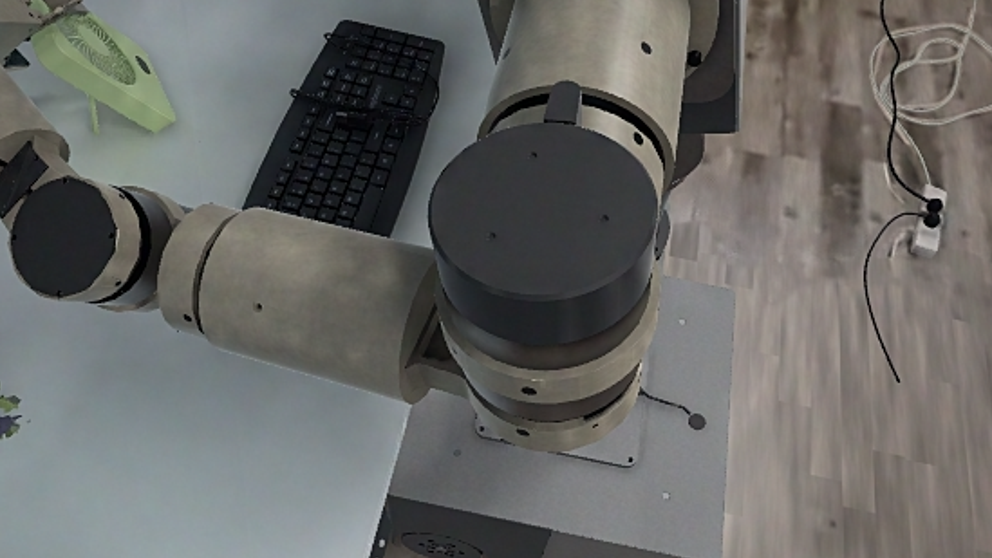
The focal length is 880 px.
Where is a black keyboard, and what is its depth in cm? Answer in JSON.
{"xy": [380, 163], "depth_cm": 98.0}
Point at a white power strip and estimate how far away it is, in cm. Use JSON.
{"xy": [929, 246], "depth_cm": 202.5}
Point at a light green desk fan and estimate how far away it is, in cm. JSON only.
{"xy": [80, 65], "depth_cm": 88.4}
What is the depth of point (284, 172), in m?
0.955
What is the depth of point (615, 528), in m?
1.312
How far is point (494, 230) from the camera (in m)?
0.406
